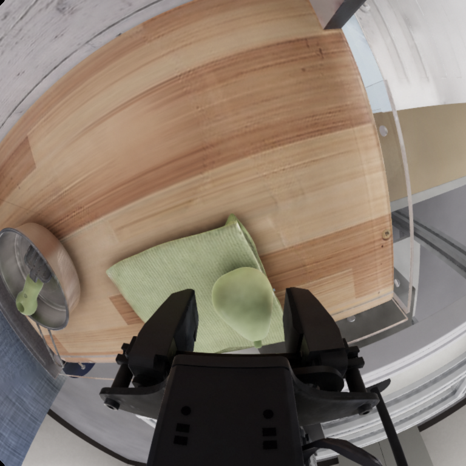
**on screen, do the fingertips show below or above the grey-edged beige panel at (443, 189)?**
Below

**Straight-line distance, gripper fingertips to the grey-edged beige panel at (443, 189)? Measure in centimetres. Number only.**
26.9

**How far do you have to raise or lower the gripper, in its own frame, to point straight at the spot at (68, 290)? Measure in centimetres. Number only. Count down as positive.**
1.3

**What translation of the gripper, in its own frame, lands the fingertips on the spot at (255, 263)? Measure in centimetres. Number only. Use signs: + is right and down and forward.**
0.8, -1.0, 2.4

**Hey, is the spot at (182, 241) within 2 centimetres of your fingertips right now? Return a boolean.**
False

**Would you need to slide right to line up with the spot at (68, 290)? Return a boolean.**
False

